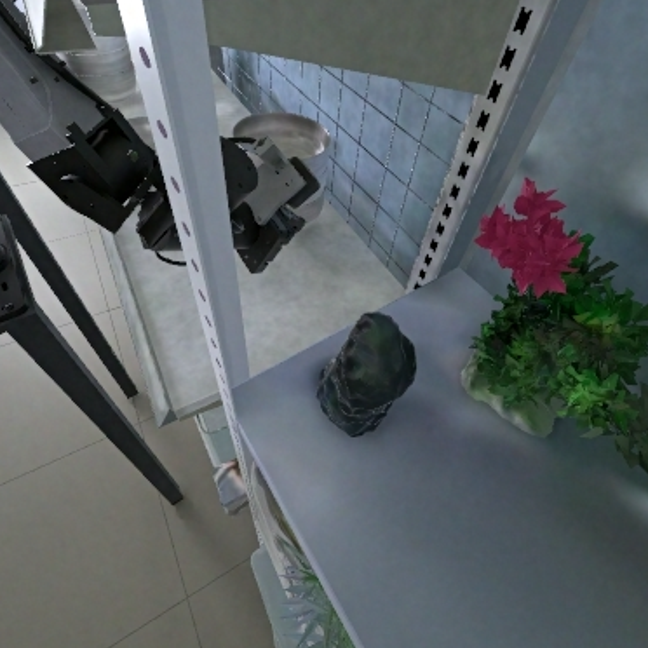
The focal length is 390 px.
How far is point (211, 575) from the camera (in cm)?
120.9
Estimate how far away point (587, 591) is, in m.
0.265
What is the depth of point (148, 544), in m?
1.247
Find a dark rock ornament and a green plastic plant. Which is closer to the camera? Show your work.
Dark rock ornament: at (377, 370), depth ~ 24.9 cm
Green plastic plant: at (549, 370), depth ~ 27.5 cm
Comparison: 24.9 < 27.5
Closer: dark rock ornament
